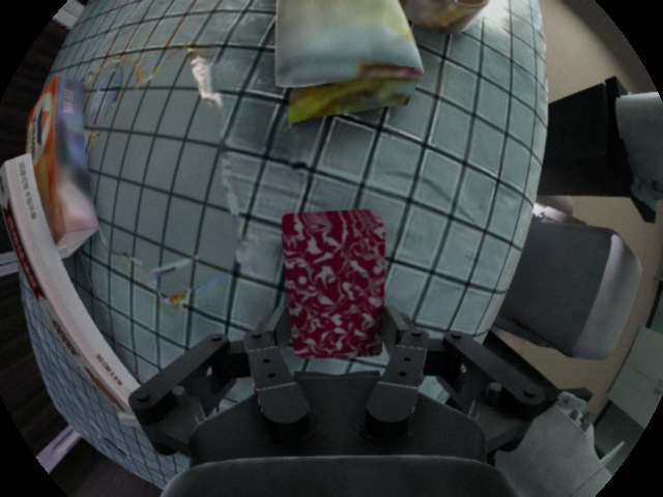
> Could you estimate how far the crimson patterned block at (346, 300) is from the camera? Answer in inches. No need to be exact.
Approximately 6in.
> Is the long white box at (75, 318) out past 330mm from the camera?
No.
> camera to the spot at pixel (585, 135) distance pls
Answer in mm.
Approximately 211mm.
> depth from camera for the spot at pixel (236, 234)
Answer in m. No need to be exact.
Approximately 0.19m.
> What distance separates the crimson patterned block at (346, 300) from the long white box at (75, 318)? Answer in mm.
Approximately 270mm.
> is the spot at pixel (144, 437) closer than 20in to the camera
Yes.
